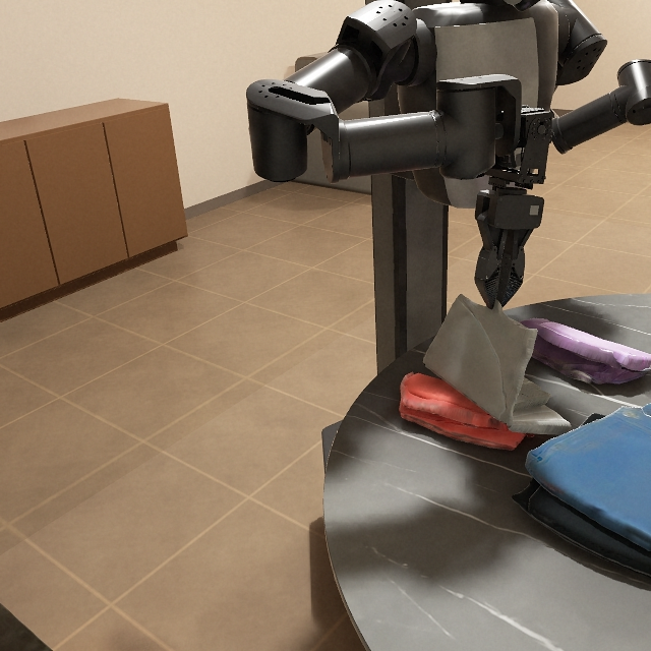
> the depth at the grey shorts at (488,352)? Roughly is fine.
The distance between the lens and the grey shorts at (488,352) is 109 cm.
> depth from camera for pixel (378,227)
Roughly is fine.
The range from the camera to pixel (378,227) is 158 cm.
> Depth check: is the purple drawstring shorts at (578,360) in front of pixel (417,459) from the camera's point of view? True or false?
False
